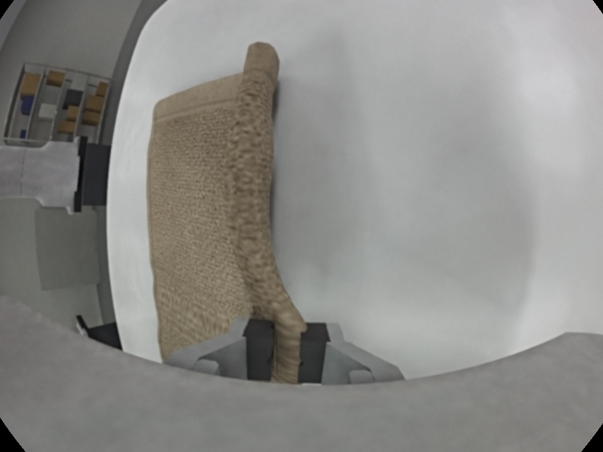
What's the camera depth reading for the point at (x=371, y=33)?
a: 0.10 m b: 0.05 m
a: 0.10 m

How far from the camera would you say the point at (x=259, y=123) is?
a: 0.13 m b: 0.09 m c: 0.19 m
b: 0.09 m

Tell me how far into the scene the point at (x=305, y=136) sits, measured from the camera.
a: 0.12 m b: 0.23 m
a: 0.12 m

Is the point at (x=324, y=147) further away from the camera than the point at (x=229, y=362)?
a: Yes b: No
a: Yes

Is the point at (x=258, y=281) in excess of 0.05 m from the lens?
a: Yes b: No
a: Yes

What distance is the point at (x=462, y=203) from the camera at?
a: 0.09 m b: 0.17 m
a: 0.09 m

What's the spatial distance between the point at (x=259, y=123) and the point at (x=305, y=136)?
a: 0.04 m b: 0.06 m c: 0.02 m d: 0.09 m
a: 0.04 m

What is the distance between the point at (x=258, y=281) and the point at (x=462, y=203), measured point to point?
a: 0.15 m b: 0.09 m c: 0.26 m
b: 0.09 m

